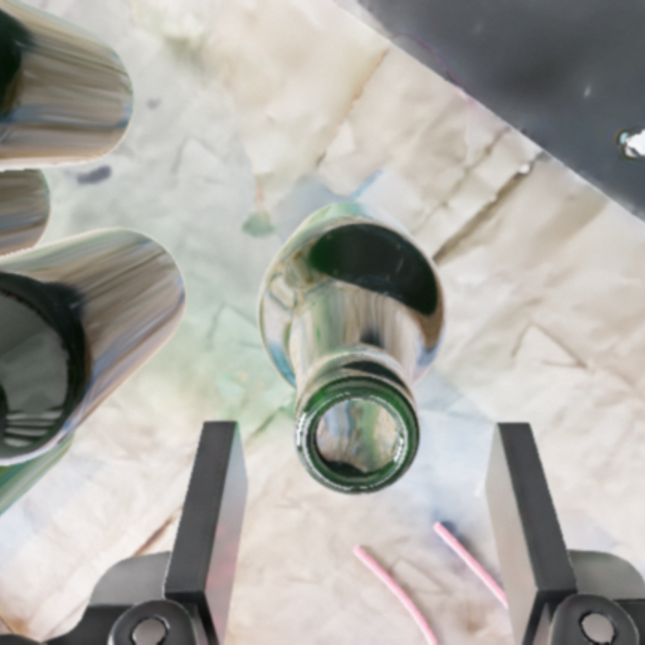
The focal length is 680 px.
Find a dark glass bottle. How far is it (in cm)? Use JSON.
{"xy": [375, 305], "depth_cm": 19.3}
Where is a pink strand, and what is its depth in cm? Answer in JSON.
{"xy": [397, 589], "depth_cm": 43.3}
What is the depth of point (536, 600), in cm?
10.8
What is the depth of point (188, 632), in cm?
9.9
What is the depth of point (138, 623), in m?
0.10
